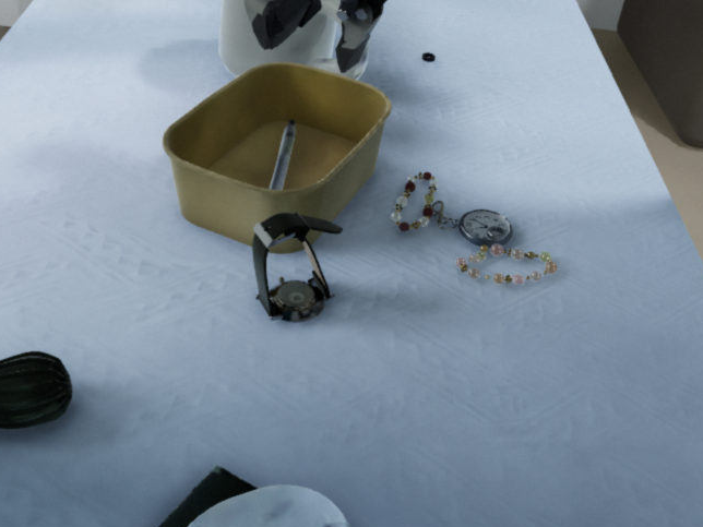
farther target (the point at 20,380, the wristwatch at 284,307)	the wristwatch at 284,307
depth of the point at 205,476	41 cm
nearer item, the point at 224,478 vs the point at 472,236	the point at 224,478
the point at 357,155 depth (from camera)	57 cm
